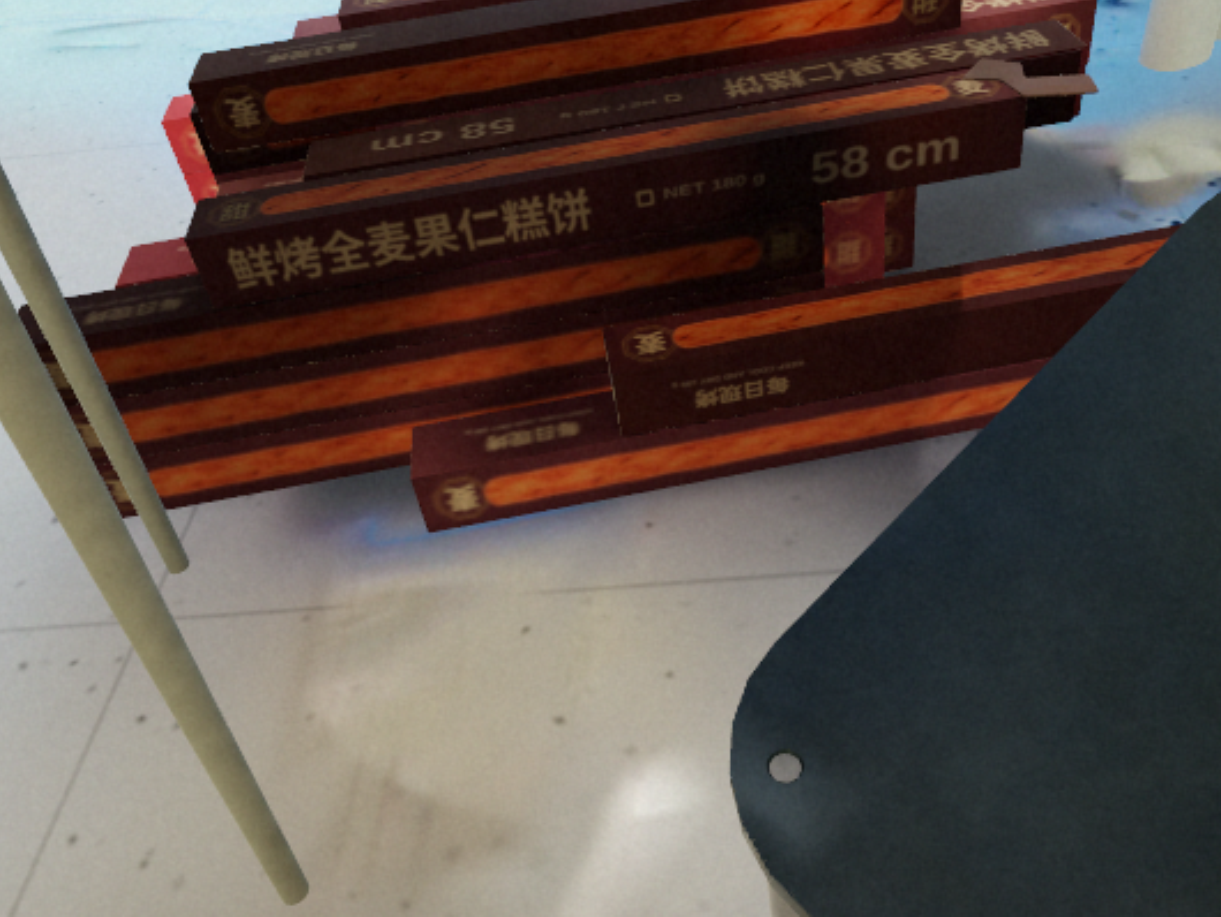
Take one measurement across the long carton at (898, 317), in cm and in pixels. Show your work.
Real span ≈ 8.0 cm
Endpoints: (891, 276), (910, 382)
Span in pixels = sqrt((910 - 891)^2 + (382 - 276)^2) = 108 px
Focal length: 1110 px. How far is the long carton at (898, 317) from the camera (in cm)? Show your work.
Distance from the camera = focal length * real span / span in pixels = 1110 * 8.0 / 108 = 82.2 cm
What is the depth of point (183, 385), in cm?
82.2
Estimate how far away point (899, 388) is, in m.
0.825
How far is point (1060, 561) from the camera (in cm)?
43.6
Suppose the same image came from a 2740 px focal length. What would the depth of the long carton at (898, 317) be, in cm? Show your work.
Distance from the camera = focal length * real span / span in pixels = 2740 * 8.0 / 108 = 203.0 cm
